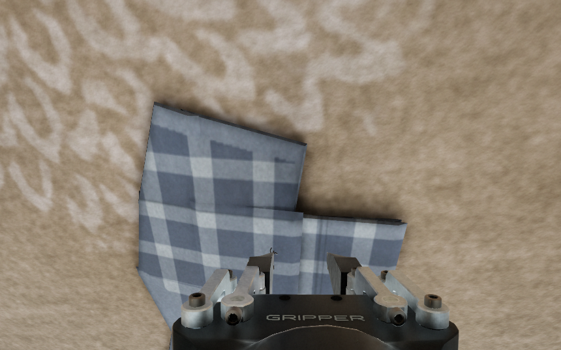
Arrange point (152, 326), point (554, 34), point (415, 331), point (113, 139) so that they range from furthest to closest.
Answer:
1. point (152, 326)
2. point (113, 139)
3. point (554, 34)
4. point (415, 331)

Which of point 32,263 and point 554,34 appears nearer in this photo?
point 554,34

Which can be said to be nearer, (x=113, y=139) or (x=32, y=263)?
(x=113, y=139)

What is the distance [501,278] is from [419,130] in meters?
0.141

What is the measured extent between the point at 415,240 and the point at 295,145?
0.372ft

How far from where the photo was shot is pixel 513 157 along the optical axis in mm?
203

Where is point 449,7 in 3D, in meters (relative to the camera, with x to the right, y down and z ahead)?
(0.082, -0.081, 0.168)

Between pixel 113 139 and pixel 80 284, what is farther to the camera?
pixel 80 284

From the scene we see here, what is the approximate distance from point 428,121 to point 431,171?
34 mm

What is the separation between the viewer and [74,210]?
27.5 cm

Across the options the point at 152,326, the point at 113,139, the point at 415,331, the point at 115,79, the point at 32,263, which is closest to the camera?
the point at 415,331

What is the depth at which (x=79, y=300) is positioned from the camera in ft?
1.113

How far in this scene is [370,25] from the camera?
177 mm

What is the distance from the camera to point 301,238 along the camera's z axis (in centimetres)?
24.6

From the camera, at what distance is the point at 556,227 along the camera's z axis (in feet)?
0.736

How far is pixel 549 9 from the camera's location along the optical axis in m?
0.163

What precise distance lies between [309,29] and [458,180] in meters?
0.129

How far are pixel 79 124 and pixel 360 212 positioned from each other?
196 mm

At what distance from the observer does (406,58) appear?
0.600 feet

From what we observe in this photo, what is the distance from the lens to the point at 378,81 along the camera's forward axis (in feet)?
0.626

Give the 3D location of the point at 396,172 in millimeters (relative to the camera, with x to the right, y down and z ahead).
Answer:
(74, -2, 219)

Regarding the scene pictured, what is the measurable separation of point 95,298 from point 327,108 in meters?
0.288

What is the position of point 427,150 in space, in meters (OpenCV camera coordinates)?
(0.089, -0.015, 0.208)
